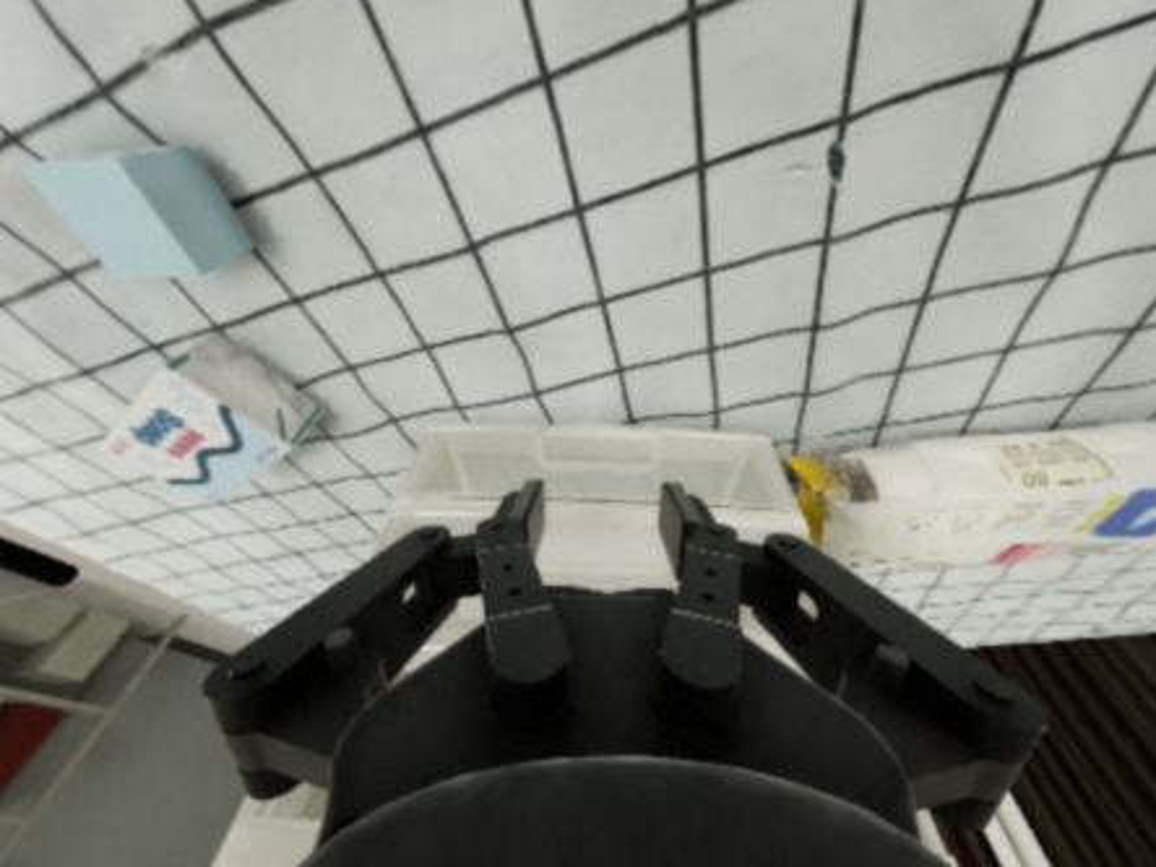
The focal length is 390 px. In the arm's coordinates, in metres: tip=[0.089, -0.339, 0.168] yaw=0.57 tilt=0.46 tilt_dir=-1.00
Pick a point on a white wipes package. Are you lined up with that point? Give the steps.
White wipes package: at (1040, 506)
Going straight down, the gripper lands at: (602, 386)
Offset right in the image ≈ 0.226 m
Offset up in the image ≈ -0.033 m
Image right, in the arm's axes = (cos(yaw), sin(yaw)) = (cos(0.57), sin(0.57)) = (0.842, 0.540)
Image up, in the arm's axes = (-sin(yaw), cos(yaw)) = (-0.540, 0.842)
Move = offset right × image right + offset up × image up = 0.226 × (0.842, 0.540) + (-0.033) × (-0.540, 0.842) = (0.208, 0.094) m
New position = tip + move = (0.089, -0.339) + (0.208, 0.094) = (0.297, -0.245) m
Length of the move = √(0.208² + 0.094²) = 0.228 m
Lined up (within 0.02 m)? 0.228 ≥ 0.02, so no
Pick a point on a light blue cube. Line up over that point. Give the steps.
Light blue cube: at (154, 230)
Going straight down, the gripper lands at: (602, 386)
Offset right in the image ≈ -0.159 m
Offset up in the image ≈ 0.083 m
Image right, in the arm's axes = (cos(yaw), sin(yaw)) = (cos(0.57), sin(0.57)) = (0.842, 0.540)
Image up, in the arm's axes = (-sin(yaw), cos(yaw)) = (-0.540, 0.842)
Move = offset right × image right + offset up × image up = -0.159 × (0.842, 0.540) + 0.083 × (-0.540, 0.842) = (-0.179, -0.016) m
New position = tip + move = (0.089, -0.339) + (-0.179, -0.016) = (-0.090, -0.355) m
Length of the move = √((-0.179)² + (-0.016)²) = 0.180 m
Lined up already (within 0.02 m)? 0.180 ≥ 0.02, so no
